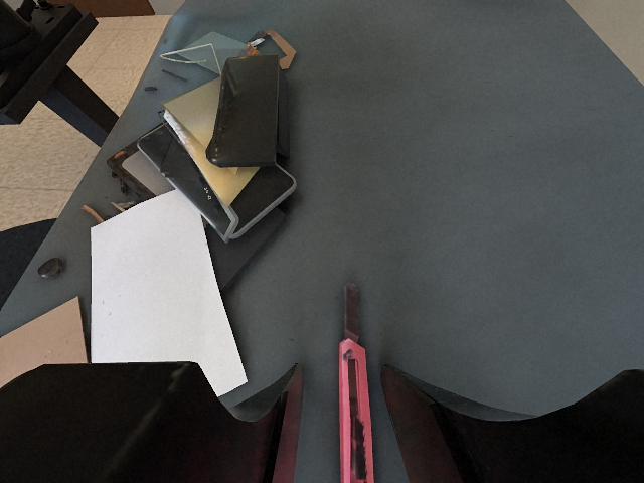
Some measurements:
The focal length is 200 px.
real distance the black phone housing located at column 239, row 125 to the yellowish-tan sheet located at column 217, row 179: 5.2 centimeters
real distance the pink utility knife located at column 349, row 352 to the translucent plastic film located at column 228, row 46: 36.8 centimeters
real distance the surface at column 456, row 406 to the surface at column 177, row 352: 15.1 centimeters
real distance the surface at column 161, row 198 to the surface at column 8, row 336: 13.0 centimeters
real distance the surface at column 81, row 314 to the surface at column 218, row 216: 11.4 centimeters
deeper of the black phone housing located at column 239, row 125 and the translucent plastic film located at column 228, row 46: the translucent plastic film
